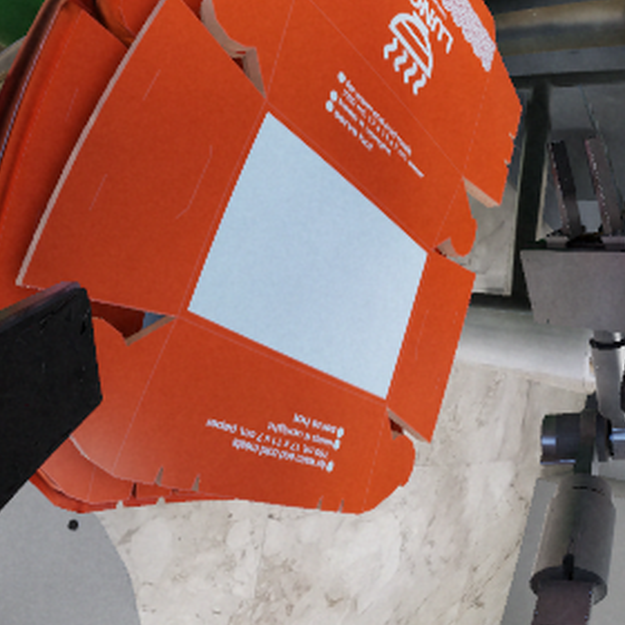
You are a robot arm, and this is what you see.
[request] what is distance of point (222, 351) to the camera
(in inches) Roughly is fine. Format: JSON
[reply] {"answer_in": 10}
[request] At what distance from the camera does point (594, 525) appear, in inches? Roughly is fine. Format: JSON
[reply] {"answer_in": 17}
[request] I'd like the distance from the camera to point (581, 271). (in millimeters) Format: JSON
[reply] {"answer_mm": 486}
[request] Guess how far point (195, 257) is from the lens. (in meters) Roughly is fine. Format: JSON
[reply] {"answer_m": 0.24}
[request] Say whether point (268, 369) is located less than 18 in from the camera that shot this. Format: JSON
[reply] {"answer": true}
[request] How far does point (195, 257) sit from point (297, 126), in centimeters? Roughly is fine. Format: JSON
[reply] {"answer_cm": 9}
